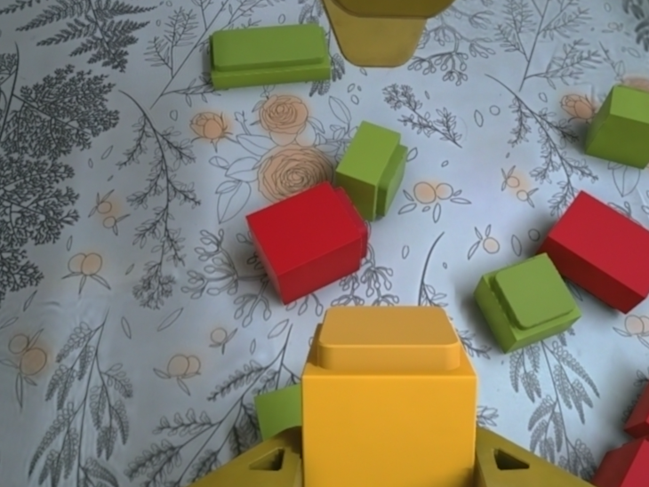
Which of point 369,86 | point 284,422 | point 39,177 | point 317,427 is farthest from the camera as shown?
point 369,86

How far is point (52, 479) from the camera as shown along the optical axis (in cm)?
21.8

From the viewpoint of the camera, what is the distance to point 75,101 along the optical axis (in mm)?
310

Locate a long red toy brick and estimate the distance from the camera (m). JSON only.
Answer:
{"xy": [612, 274], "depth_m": 0.225}

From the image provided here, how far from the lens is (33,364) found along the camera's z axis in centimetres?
24.0

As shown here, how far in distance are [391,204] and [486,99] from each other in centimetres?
8.9

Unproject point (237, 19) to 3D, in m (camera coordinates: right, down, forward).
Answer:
(-0.050, -0.131, 0.339)

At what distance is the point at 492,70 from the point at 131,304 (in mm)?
230

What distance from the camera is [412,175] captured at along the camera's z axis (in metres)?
0.282

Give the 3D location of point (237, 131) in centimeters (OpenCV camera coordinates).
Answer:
(-4.5, -5.9, 29.8)

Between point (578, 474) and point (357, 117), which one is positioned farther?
point (357, 117)

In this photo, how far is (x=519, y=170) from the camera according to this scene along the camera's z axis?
0.924 ft

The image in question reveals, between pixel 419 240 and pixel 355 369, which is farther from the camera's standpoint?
pixel 419 240

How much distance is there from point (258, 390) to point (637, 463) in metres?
0.146

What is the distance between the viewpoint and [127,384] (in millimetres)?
235

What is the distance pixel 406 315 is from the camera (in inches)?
4.60

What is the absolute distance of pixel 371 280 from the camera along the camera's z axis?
0.254m

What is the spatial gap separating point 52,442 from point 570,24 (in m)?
0.350

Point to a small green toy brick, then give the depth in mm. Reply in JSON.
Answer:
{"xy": [645, 113], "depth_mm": 257}
